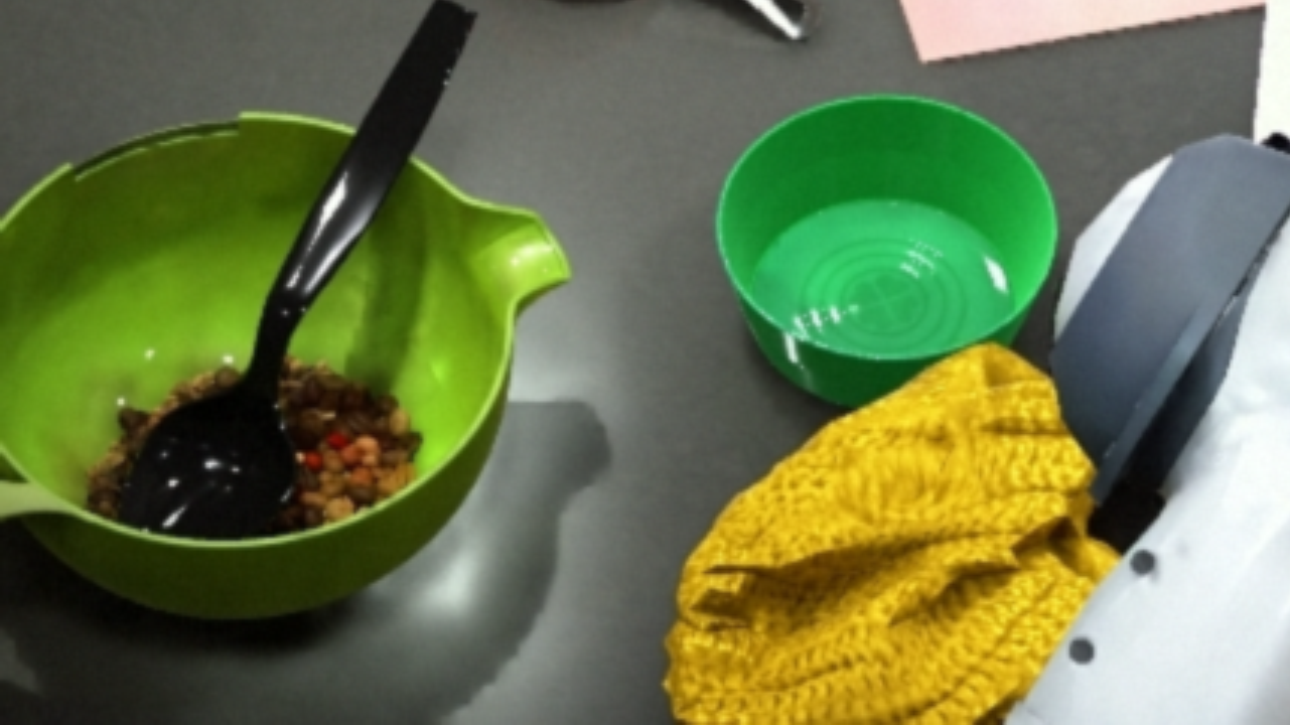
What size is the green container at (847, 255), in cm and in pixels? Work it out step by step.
Actual size ≈ 11.7 cm
Opposite edges: (737, 299), (1039, 169)
Apparent size = √((1039 - 737)² + (299 - 169)²) = 329 px
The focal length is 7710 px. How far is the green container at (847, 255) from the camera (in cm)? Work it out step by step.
Distance = focal length × actual size / apparent size = 7710 × 11.7 / 329 = 274.2 cm
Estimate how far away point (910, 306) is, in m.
2.737
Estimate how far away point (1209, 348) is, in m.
2.164
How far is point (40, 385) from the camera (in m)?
2.665
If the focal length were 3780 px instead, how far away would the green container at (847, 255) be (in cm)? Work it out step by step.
Distance = focal length × actual size / apparent size = 3780 × 11.7 / 329 = 134.4 cm
